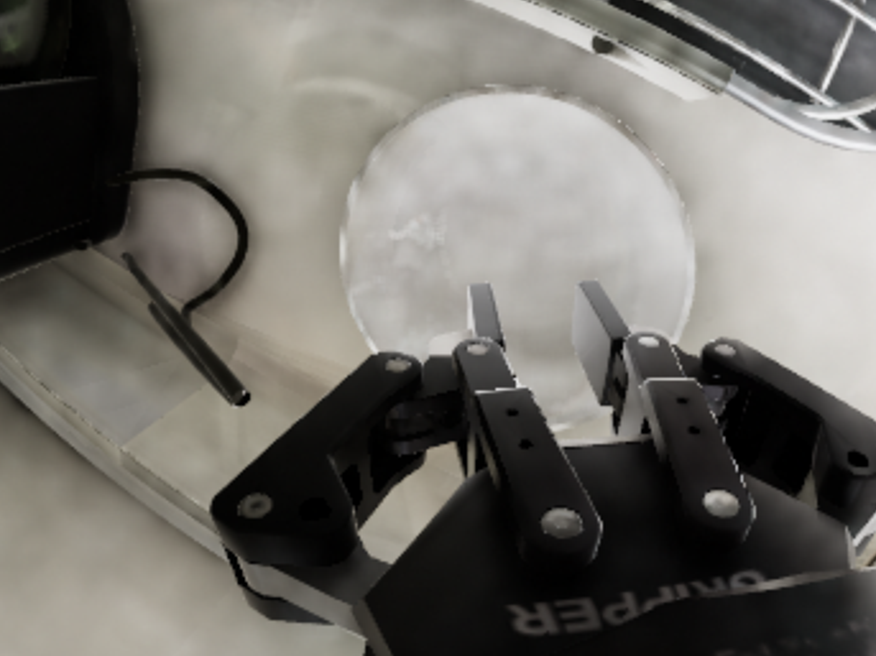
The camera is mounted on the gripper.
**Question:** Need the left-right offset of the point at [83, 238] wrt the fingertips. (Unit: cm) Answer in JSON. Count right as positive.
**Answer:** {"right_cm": -23.8}

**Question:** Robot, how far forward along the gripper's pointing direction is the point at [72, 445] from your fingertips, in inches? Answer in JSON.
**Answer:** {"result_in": 1.3}

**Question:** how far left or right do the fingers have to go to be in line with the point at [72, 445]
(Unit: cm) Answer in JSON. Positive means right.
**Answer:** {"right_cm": -21.5}

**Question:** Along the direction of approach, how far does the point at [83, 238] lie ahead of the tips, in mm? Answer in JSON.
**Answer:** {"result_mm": 121}

